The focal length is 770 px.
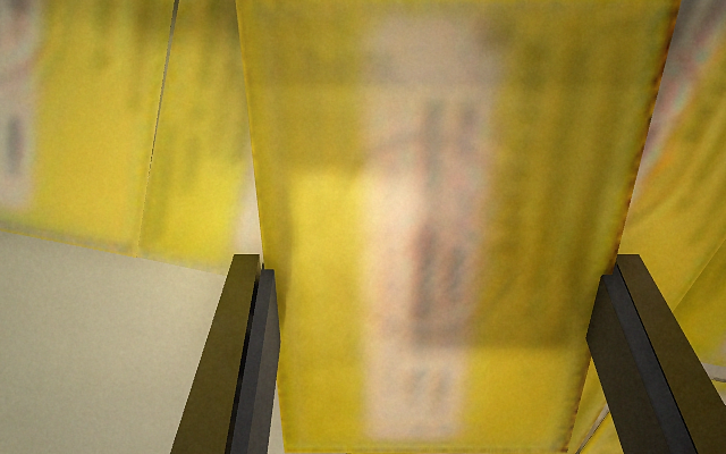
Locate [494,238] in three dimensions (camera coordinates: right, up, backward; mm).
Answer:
(20, -2, -116)

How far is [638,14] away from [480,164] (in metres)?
0.028

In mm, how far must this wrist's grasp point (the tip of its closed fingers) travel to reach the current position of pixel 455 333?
7

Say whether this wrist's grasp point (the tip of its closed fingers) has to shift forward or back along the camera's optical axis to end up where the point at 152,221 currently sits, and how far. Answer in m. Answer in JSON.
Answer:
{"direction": "forward", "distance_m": 0.018}

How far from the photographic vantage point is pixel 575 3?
94mm

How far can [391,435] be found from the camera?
144 mm

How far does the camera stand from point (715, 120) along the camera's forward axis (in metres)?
0.136

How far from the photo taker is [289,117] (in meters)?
0.103

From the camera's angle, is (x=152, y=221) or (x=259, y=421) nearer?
(x=259, y=421)

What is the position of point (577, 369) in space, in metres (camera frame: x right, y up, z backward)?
(0.037, -0.025, -0.133)

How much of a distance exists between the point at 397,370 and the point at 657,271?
59 mm

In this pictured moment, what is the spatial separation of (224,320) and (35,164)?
52mm

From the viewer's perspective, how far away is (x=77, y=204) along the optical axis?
14.2cm

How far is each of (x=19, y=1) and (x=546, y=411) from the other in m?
0.112

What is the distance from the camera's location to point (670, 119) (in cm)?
13.5

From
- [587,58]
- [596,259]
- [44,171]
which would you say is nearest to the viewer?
[587,58]

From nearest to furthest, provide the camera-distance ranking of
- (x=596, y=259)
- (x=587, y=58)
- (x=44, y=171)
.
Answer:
1. (x=587, y=58)
2. (x=596, y=259)
3. (x=44, y=171)

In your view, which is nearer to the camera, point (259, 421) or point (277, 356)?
point (259, 421)

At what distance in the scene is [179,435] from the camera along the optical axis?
94 millimetres

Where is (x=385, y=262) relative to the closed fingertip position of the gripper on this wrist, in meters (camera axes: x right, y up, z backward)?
(-0.008, 0.006, 0.008)

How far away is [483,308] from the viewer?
0.408ft

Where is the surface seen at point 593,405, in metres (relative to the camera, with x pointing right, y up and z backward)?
(0.053, -0.041, -0.177)

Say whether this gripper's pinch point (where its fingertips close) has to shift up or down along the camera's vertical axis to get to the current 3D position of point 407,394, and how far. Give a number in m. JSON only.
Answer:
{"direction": "down", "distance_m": 0.019}

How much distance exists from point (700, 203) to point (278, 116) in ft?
0.283

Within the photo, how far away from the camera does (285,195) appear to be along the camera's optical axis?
0.365 ft

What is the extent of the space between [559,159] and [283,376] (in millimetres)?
61

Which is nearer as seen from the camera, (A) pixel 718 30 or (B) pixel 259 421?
(B) pixel 259 421
